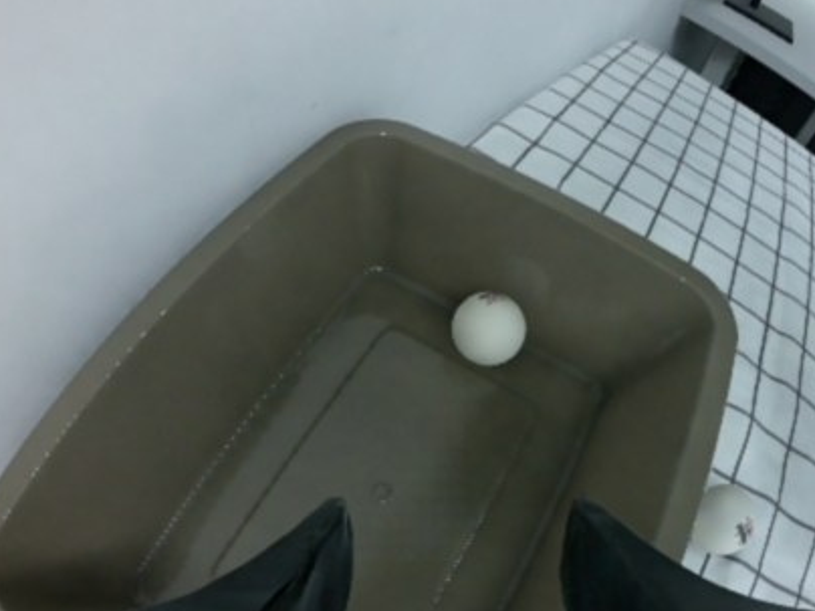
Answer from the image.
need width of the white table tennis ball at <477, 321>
The white table tennis ball at <477, 321>: about 3.9 centimeters.
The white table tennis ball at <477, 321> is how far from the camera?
26.5 centimeters, roughly.
